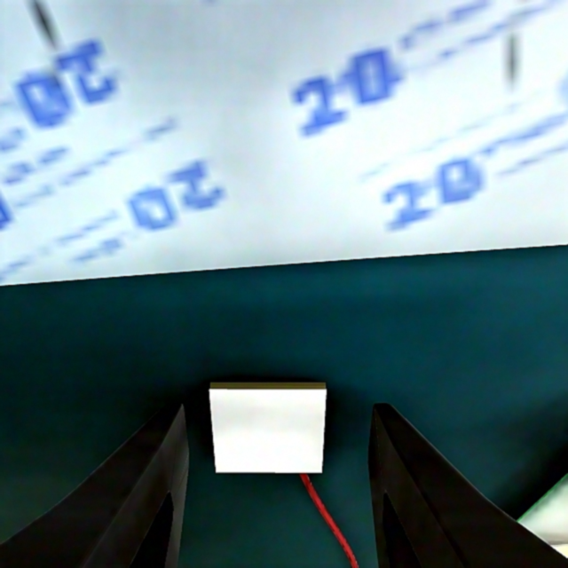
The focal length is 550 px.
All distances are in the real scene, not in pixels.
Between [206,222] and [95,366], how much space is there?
0.039 m

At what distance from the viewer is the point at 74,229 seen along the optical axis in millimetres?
78

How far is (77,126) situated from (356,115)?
3.6cm

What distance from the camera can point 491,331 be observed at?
0.310ft

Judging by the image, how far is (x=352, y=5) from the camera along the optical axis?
63mm

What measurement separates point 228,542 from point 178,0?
0.108 m

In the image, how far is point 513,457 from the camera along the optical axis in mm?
109

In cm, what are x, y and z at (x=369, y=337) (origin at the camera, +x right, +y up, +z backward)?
(1.5, -0.9, -9.5)

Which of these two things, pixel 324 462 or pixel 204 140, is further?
pixel 324 462

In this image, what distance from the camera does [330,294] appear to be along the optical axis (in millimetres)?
91

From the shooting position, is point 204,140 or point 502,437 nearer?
point 204,140

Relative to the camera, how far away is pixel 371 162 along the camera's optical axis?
0.238 ft

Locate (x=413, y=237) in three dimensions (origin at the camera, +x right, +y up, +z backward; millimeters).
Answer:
(18, 7, -78)

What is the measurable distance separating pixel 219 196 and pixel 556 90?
0.146ft

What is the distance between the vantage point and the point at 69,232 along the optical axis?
7.8 centimetres

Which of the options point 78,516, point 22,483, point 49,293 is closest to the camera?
point 78,516

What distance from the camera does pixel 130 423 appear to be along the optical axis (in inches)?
4.13

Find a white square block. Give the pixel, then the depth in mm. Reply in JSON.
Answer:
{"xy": [248, 442], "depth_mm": 102}
